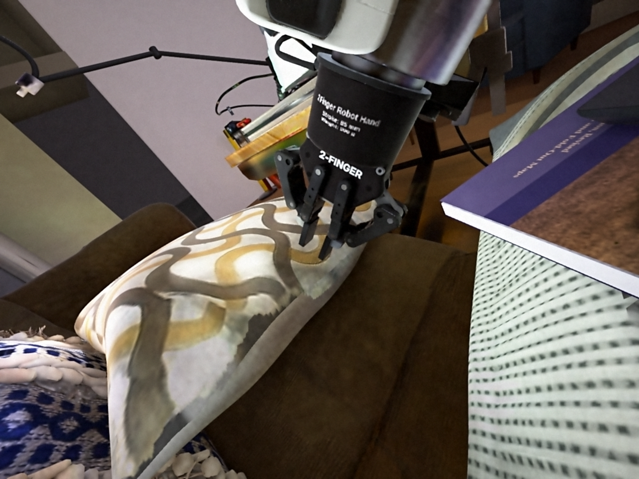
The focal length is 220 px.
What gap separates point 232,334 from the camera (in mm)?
175

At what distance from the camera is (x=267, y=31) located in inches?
17.09

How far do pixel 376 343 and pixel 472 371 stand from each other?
147 mm

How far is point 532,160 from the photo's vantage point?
12.3cm

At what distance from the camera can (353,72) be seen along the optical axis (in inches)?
4.70

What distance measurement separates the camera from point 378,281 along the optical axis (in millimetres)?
340

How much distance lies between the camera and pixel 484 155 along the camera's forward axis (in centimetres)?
132.7

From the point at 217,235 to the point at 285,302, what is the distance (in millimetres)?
171

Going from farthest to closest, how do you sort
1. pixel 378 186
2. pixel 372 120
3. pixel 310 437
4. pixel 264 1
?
pixel 310 437 → pixel 378 186 → pixel 372 120 → pixel 264 1

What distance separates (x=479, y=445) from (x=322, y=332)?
0.231 metres

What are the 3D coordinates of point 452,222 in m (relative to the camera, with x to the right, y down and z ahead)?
(0.624, -0.081, 1.037)

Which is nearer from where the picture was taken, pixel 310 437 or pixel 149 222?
pixel 310 437

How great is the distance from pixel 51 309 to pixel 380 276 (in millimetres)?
1131

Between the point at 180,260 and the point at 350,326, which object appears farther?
the point at 350,326

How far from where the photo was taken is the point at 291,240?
29.9 centimetres

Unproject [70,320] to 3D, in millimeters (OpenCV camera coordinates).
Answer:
(-901, 294, 800)

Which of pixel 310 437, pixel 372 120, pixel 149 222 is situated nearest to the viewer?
pixel 372 120

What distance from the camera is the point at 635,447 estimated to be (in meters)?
0.066

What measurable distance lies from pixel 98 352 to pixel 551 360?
53.9cm

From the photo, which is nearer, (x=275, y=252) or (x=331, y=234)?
(x=331, y=234)

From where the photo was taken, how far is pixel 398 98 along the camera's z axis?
0.125 metres

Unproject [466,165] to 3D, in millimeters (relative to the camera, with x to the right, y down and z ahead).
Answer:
(890, -446, 1337)

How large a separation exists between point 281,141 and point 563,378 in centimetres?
57.5
